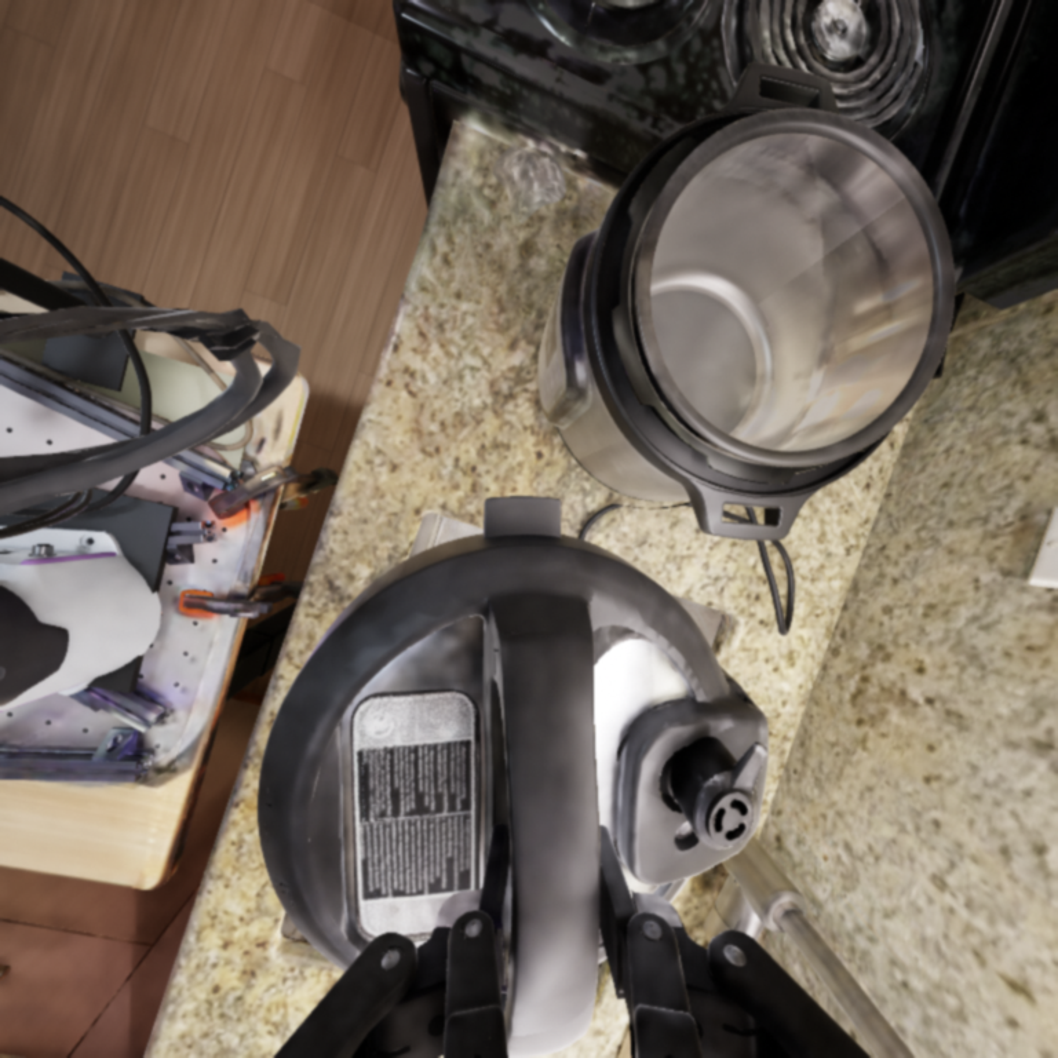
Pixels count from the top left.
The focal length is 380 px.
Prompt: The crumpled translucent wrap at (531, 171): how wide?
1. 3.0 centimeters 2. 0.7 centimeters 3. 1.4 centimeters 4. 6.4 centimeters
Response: 4

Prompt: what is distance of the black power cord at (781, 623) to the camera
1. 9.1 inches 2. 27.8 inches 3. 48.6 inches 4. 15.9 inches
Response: 4

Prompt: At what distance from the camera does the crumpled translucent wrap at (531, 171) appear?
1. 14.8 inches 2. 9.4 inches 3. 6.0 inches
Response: 1

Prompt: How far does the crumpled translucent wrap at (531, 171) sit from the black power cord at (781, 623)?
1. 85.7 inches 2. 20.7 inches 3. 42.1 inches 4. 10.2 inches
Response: 2

